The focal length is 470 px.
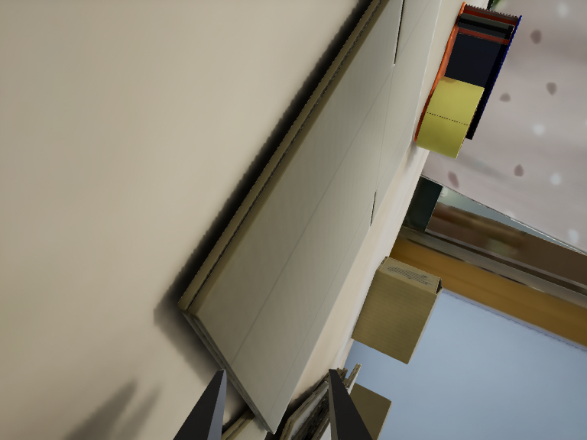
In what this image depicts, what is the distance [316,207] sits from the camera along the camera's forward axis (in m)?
0.20

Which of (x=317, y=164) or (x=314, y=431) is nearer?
(x=317, y=164)

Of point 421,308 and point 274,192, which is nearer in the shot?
point 274,192

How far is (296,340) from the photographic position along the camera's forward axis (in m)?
0.26

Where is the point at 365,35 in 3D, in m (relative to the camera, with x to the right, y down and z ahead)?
(0.027, -0.070, 0.178)

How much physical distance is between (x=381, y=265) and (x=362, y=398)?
0.783 feet

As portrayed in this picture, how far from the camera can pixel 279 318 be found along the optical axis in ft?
0.67

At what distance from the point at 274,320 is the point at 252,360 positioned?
1.9 centimetres

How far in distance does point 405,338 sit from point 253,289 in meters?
0.63

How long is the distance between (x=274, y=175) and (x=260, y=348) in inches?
3.27

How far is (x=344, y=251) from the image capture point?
0.993ft

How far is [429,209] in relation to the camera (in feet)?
3.87

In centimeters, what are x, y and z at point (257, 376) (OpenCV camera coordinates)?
(-1.6, 6.9, 20.7)

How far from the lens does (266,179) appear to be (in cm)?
14.5

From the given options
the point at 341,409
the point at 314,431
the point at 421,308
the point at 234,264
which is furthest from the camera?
the point at 421,308

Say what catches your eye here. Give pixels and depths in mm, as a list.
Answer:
- flat cardboard blank (371, 91): 215 mm

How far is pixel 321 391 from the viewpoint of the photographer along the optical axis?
1.656 ft

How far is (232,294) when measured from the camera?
0.465 feet
